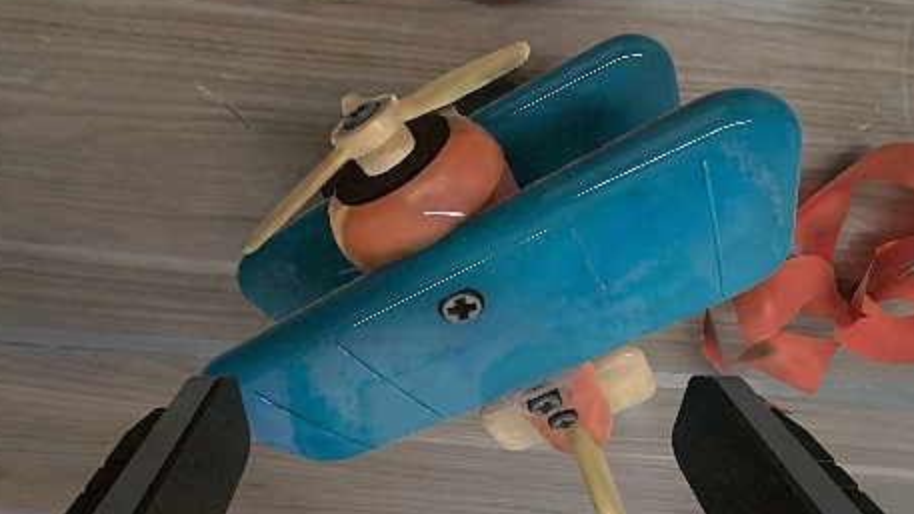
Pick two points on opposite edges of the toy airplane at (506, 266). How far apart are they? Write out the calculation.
Actual size: about 19.6 cm
Edge pixels: (433, 425), (613, 36)
Size in the image = sqrt((613 - 433)^2 + (425 - 36)^2) = 429 px
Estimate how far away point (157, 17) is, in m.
0.26
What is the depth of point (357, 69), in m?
0.27
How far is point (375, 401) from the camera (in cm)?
19.1
